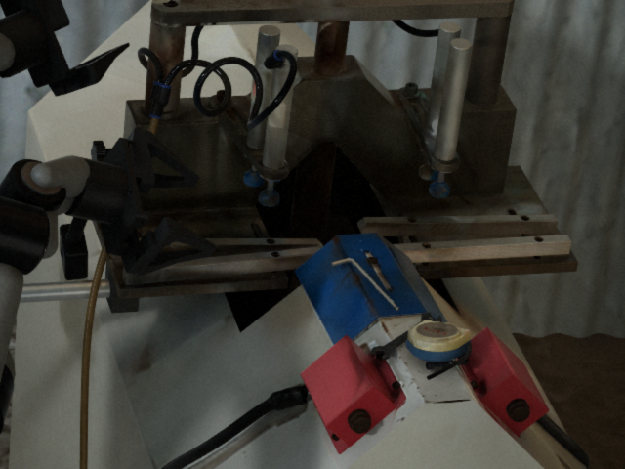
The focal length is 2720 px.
The distance from the camera to the tape measure seen at [424, 340] comes out to 10.1 ft.
The camera is separated from the spot at [395, 407] by 10.0 ft.
The z-distance from the camera to the hex key seen at [395, 306] is 10.5 ft.
The estimated depth of the spot at [205, 74] from the camera is 10.5 ft.
Looking through the camera, the spot at [554, 438] is about 11.0 ft away.
Along the camera's viewing axis, the spot at [402, 124] is 11.3 ft out.
For the spot at [500, 34] versus the spot at [130, 231], closer to the camera is the spot at [130, 231].
